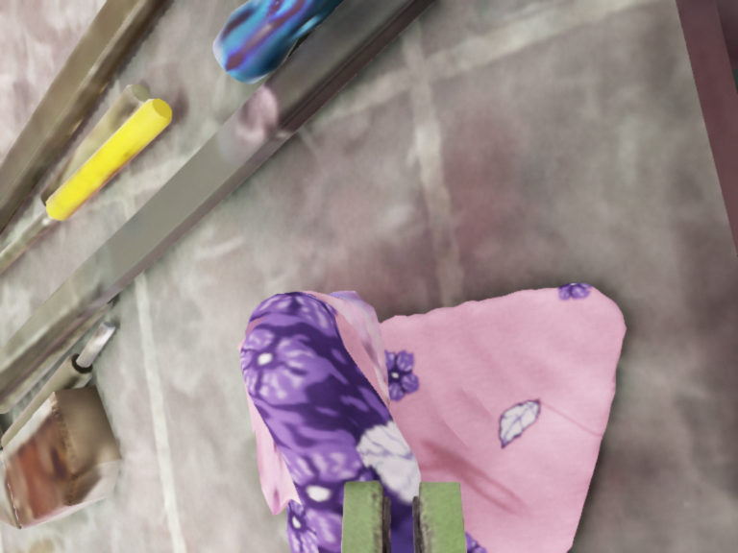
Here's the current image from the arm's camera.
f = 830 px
Tell me the sideways offset of the rusty block located at x=72, y=430 relative to the end effector. (Unit: cm) Tell me briefly. Probably 12.4 centimeters to the left.
From the wrist camera, does the yellow handled screwdriver located at x=131, y=146 show up left or right of the gripper? Tell me briefly. Left, I think.
Measured only along the gripper's pointing direction, how far away from the fingertips is the yellow handled screwdriver located at x=131, y=146? (Unit: cm) Tell me briefly. Approximately 16.4 centimeters.
How far vertically does the yellow handled screwdriver located at x=131, y=146 sit from the gripper's forward line, in the gripper's own frame? (Unit: cm) Tell me briefly. Approximately 3.8 centimeters up.
